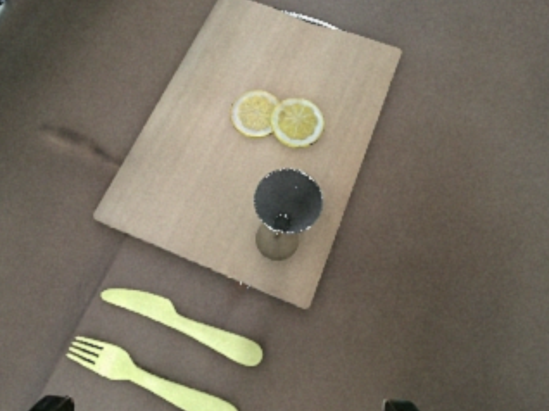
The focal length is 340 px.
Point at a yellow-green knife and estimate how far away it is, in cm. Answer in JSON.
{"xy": [194, 328], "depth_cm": 32.2}
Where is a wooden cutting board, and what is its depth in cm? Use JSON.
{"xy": [201, 171], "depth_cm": 36.1}
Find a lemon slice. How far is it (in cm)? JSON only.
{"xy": [251, 113], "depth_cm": 37.8}
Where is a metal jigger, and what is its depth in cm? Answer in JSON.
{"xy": [294, 199], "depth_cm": 26.3}
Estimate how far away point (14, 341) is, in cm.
32.6
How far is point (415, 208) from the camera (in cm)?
36.3
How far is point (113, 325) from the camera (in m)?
0.33
